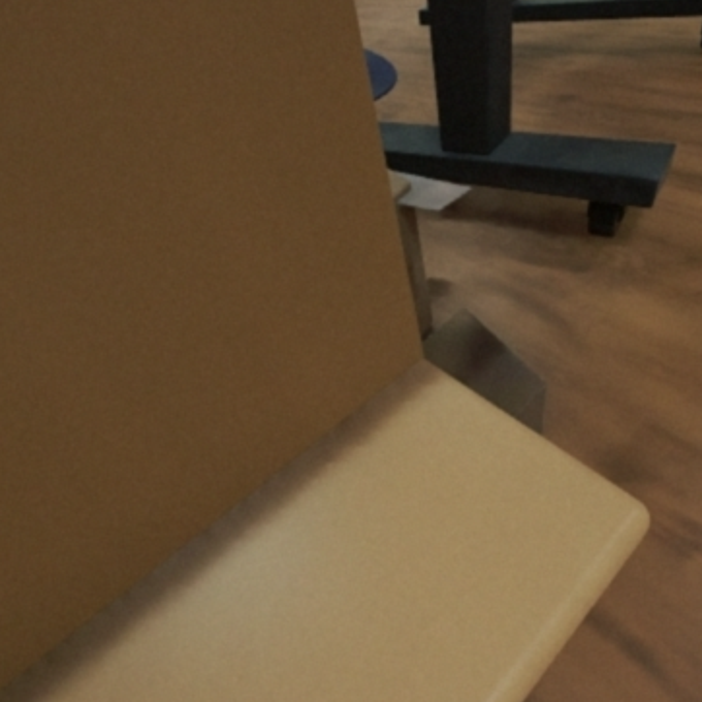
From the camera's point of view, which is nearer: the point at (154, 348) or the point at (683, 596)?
point at (154, 348)
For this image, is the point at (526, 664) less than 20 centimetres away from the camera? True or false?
true
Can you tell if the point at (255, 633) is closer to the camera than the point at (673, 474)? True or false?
true
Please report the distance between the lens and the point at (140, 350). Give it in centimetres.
14.7
